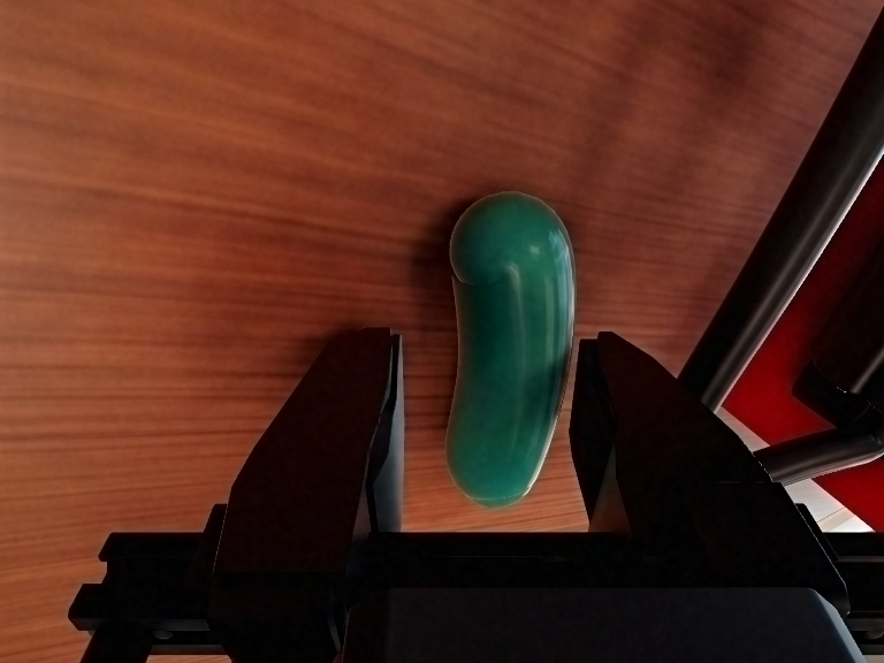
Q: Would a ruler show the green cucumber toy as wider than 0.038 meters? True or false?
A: false
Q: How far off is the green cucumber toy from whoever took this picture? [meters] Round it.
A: 0.09 meters
